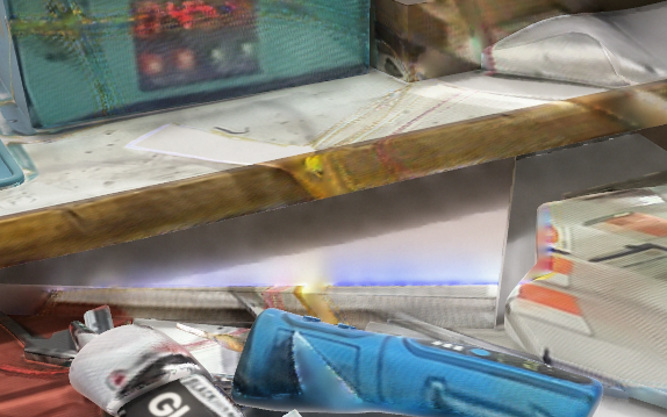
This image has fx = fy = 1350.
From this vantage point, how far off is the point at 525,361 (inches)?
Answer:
The camera is separated from the point at 525,361 by 17.1 in.
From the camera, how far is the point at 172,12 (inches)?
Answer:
The range from the camera to the point at 172,12 is 21.8 in.
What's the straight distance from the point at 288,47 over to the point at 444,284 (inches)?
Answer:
The vector from the point at 288,47 to the point at 444,284 has a length of 5.4 in.
